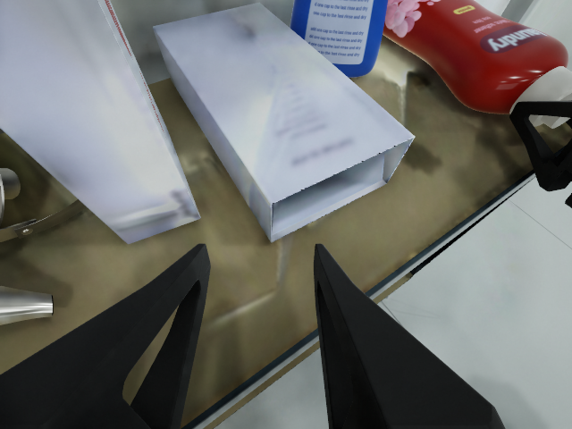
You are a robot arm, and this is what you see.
Input: Depth estimate for the spot at pixel (105, 207), please. (Unit: centimeters) Return JSON.
Output: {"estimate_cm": 15.6}
Input: What's the camera depth reading for the red softener bottle @ (482, 68), in centimeters? Return JSON.
Output: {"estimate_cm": 23.8}
Input: Which is farther away in this picture, the spot at pixel (94, 85) or the silver teapot @ (15, 305)? Return JSON.
Output: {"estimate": "silver teapot @ (15, 305)"}
Input: What's the camera's distance to the spot at pixel (264, 138), in centimeters? Return JSON.
Output: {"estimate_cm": 17.6}
